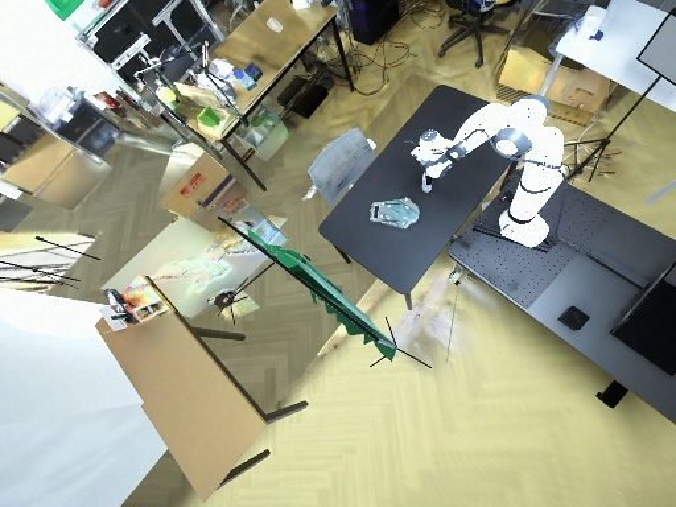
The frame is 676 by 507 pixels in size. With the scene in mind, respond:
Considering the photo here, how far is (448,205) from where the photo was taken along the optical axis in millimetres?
1739

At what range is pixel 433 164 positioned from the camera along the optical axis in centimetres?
134.9

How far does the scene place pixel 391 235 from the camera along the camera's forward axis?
1.766 metres

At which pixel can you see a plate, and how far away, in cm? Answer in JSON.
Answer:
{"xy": [400, 211], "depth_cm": 177.6}

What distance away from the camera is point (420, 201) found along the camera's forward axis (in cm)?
178.9

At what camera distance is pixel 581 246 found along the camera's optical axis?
4.867ft

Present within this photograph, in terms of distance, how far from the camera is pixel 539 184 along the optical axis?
1.139 metres

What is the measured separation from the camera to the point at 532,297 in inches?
57.79

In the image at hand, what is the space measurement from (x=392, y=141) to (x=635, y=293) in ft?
4.815

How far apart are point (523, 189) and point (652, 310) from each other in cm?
83.4

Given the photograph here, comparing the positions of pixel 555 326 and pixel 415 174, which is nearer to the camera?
pixel 555 326

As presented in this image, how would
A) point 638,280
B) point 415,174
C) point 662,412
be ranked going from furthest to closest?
1. point 415,174
2. point 638,280
3. point 662,412

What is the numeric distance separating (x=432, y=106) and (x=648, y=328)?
1.616 meters

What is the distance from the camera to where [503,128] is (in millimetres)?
1014

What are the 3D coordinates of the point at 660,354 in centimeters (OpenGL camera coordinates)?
(135.5, -42.4, -127.7)

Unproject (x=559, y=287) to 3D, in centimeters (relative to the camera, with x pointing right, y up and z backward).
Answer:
(106.4, -16.2, -146.4)

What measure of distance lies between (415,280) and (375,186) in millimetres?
640

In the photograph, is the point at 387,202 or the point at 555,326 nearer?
the point at 555,326
